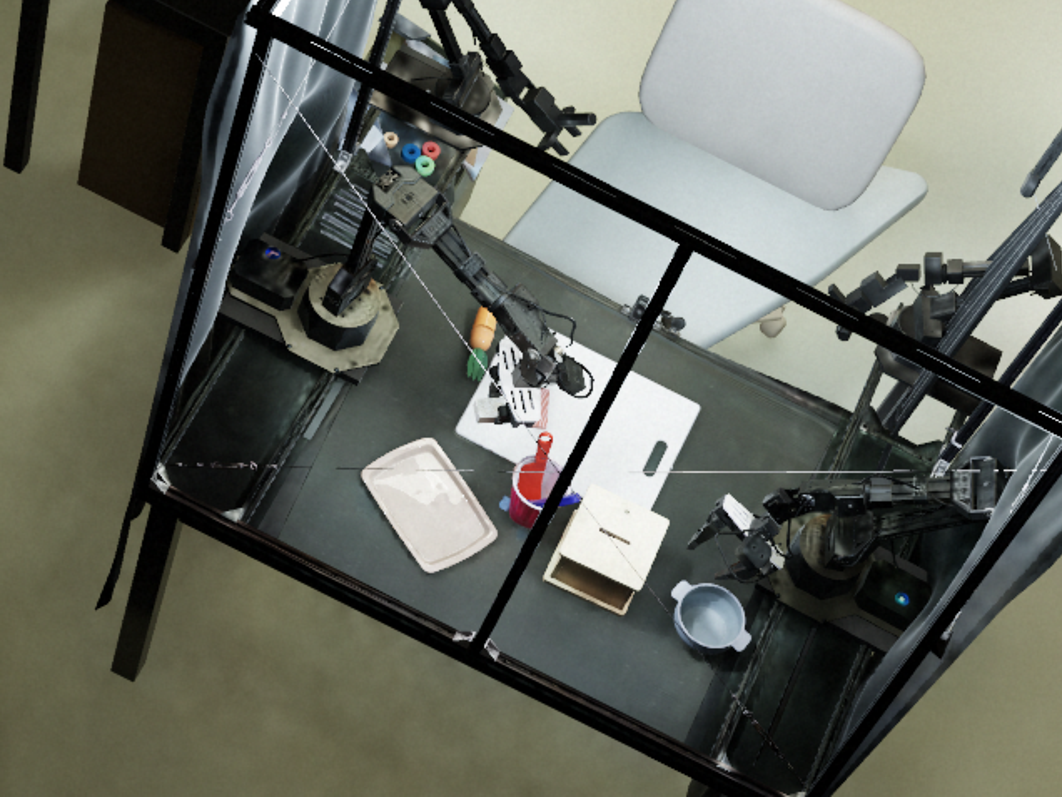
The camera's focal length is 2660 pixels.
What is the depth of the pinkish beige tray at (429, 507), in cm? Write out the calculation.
Actual size ≈ 22.5 cm
Edge pixels: (393, 451), (465, 559)
Size in the image = sqrt((465 - 393)^2 + (559 - 451)^2) = 130 px
Distance = focal length * actual size / size in the image = 2660 * 22.5 / 130 = 460.4 cm
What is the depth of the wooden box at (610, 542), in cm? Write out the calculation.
Actual size ≈ 18.5 cm
Edge pixels: (583, 601), (630, 501)
Size in the image = sqrt((630 - 583)^2 + (601 - 501)^2) = 110 px
Distance = focal length * actual size / size in the image = 2660 * 18.5 / 110 = 447.4 cm
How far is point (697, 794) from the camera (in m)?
5.07
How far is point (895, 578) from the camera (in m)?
4.57
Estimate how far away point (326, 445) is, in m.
4.49
